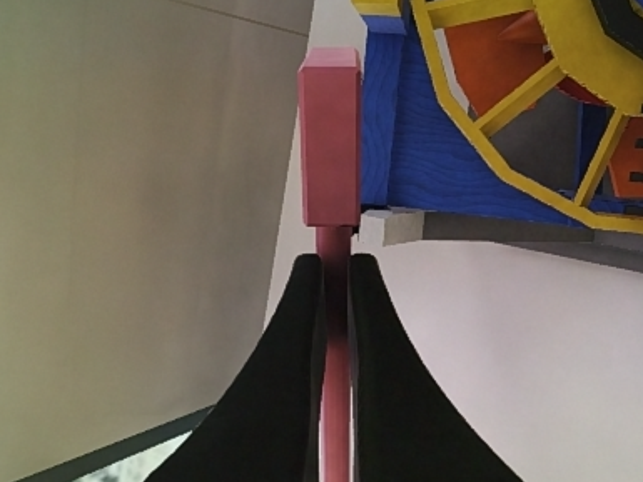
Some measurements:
Looking at this photo, is the guide wheel at <551, 2> or the point at <491, 362> farther from where the picture was taken? Answer in JSON. -> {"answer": "point at <491, 362>"}
Estimate how far the point at <453, 397> lies from the guide wheel at <551, 2> in the physical scene. Give it in metres. Answer in JSON. -> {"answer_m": 0.352}
Figure out whether the point at <565, 124> or the point at <505, 427> is nearer the camera. Answer in JSON. -> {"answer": "point at <565, 124>"}
For this image, determine the depth of the point at <453, 397>. Give it in metres. Answer in JSON. -> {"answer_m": 0.489}
What's the 3D distance the point at <413, 429> to the point at <379, 89>, in metres? Answer in JSON. -> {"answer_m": 0.255}
What's the straight distance from the point at <565, 124> over to the point at <491, 362>, in metres? Answer in JSON. -> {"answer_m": 0.198}
how about the point at <523, 227>, is it farther than 0.84 m from the camera
Answer in JSON. -> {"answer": false}
If I'm looking through this camera, how far away is the point at <379, 89>, in metres? Answer in JSON. -> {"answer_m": 0.310}
